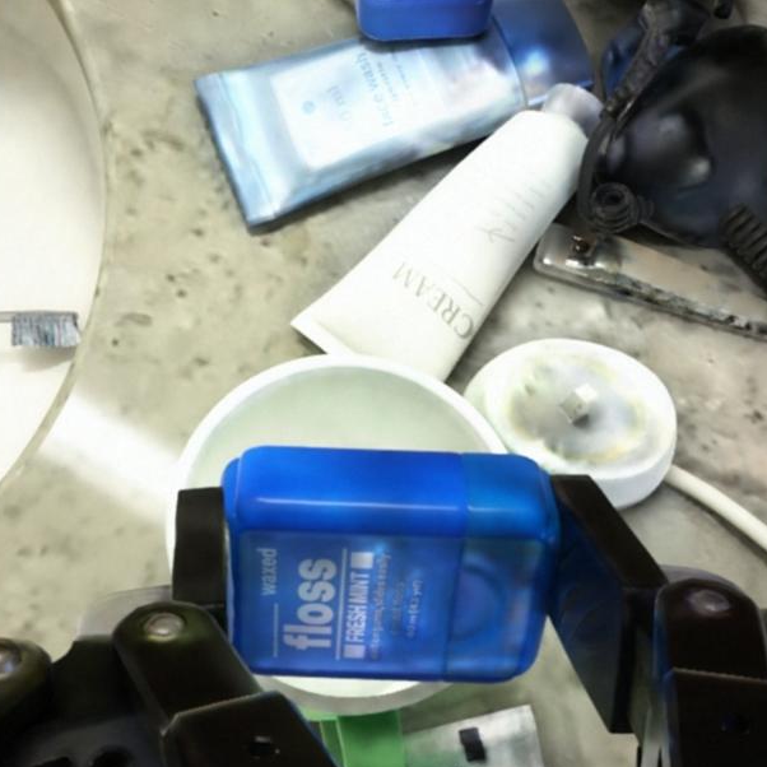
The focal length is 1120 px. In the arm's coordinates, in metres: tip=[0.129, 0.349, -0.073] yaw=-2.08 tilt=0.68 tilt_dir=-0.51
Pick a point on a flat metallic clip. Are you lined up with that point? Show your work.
Flat metallic clip: at (622, 264)
Where the gripper would land if lowered vertically: (376, 538)
Offset right in the picture ≈ 0.097 m
Offset up in the picture ≈ 0.106 m
Picture right, in the arm's axes = (cos(yaw), sin(yaw)) = (cos(-2.08), sin(-2.08)) = (-0.487, -0.873)
Picture up, in the arm's axes = (-sin(yaw), cos(yaw)) = (0.873, -0.487)
Move = offset right × picture right + offset up × picture up = 0.097 × (-0.487, -0.873) + 0.106 × (0.873, -0.487) = (0.045, -0.136) m
Target = tip + move = (0.129, 0.349) + (0.045, -0.136) = (0.174, 0.213) m
Distance to move = √(0.045² + (-0.136)²) = 0.143 m
Lined up (within 0.02 m)? 0.143 ≥ 0.02, so no
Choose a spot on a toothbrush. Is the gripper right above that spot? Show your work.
Toothbrush: at (26, 334)
Where the gripper would land if lowered vertically: (376, 538)
Offset right in the picture ≈ -0.100 m
Offset up in the picture ≈ 0.130 m
Picture right, in the arm's axes = (cos(yaw), sin(yaw)) = (cos(-2.08), sin(-2.08)) = (-0.487, -0.873)
Picture up, in the arm's axes = (-sin(yaw), cos(yaw)) = (0.873, -0.487)
Move = offset right × picture right + offset up × picture up = -0.100 × (-0.487, -0.873) + 0.130 × (0.873, -0.487) = (0.162, 0.024) m
Target = tip + move = (0.129, 0.349) + (0.162, 0.024) = (0.291, 0.373) m
Distance to move = √(0.162² + 0.024²) = 0.164 m
Lined up (within 0.02 m)? 0.164 ≥ 0.02, so no
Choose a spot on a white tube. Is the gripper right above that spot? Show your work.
White tube: at (389, 308)
Where the gripper would land if lowered vertically: (376, 538)
Offset right in the picture ≈ 0.024 m
Offset up in the picture ≈ 0.092 m
Picture right, in the arm's axes = (cos(yaw), sin(yaw)) = (cos(-2.08), sin(-2.08)) = (-0.487, -0.873)
Picture up, in the arm's axes = (-sin(yaw), cos(yaw)) = (0.873, -0.487)
Move = offset right × picture right + offset up × picture up = 0.024 × (-0.487, -0.873) + 0.092 × (0.873, -0.487) = (0.069, -0.066) m
Target = tip + move = (0.129, 0.349) + (0.069, -0.066) = (0.198, 0.283) m
Distance to move = √(0.069² + (-0.066)²) = 0.095 m
Lined up (within 0.02 m)? 0.095 ≥ 0.02, so no
